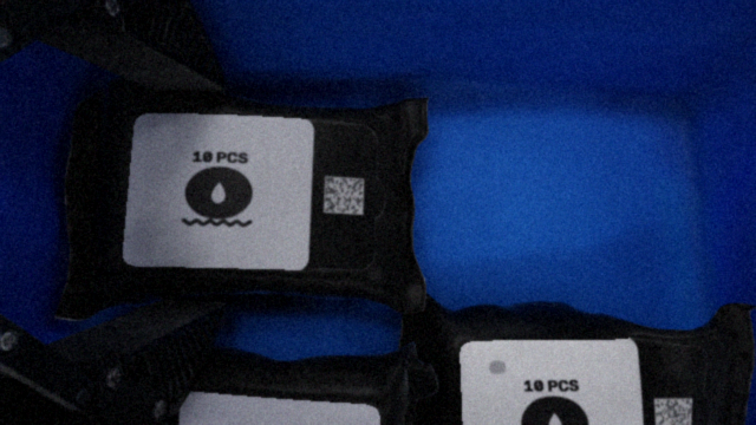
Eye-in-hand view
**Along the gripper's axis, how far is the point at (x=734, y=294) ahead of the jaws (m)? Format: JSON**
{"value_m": 0.04}

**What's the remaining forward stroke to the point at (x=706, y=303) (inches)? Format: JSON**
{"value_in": 2}

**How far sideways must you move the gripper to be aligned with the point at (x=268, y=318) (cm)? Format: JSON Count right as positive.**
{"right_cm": 2}

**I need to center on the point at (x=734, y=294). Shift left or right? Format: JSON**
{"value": "right"}

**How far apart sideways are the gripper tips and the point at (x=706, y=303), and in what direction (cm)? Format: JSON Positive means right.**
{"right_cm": 21}

